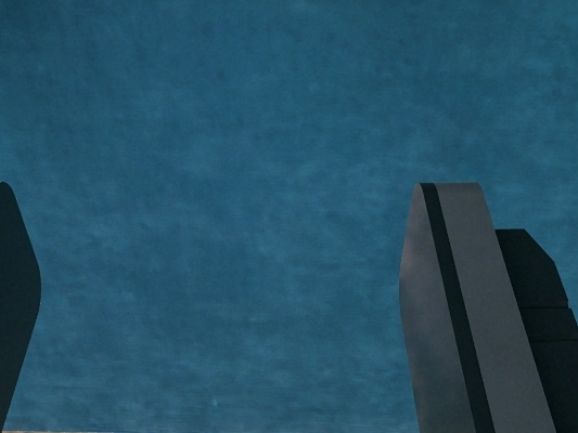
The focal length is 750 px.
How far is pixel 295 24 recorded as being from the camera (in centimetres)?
39.4

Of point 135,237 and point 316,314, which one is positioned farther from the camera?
point 316,314

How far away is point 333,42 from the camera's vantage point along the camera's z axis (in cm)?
40.2

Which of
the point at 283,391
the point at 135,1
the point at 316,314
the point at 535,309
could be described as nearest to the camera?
the point at 535,309

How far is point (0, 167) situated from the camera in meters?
0.462

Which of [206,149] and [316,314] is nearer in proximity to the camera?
[206,149]

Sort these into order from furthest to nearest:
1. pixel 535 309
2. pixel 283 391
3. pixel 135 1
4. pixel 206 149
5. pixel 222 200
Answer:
pixel 283 391, pixel 222 200, pixel 206 149, pixel 135 1, pixel 535 309

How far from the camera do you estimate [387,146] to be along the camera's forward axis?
0.453m

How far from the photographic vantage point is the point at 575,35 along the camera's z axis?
40.0 centimetres

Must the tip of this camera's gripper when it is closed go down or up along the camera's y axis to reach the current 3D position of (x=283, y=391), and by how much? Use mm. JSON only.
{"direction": "down", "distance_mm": 144}

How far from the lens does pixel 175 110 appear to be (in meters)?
0.433

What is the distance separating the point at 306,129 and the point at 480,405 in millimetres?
385

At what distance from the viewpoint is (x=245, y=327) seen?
1.899ft

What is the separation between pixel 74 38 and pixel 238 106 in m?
0.096

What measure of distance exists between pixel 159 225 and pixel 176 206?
0.022 m

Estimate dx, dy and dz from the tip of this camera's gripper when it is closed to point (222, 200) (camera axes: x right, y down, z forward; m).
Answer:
(-0.034, -0.015, 0.393)

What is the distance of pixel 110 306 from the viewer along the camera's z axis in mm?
560

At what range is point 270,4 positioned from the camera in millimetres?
386

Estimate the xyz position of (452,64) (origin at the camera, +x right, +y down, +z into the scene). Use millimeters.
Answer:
(89, -83, 412)

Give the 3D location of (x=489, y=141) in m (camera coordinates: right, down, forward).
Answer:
(0.120, -0.045, 0.450)

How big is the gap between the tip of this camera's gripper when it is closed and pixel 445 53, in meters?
0.343

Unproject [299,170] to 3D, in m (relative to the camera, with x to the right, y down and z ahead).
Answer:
(0.007, -0.029, 0.466)

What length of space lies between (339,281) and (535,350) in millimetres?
470

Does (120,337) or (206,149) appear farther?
(120,337)

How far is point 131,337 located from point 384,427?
0.833 feet

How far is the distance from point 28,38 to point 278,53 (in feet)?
0.436

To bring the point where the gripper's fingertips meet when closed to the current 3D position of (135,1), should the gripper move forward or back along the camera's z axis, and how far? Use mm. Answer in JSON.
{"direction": "forward", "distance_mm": 294}
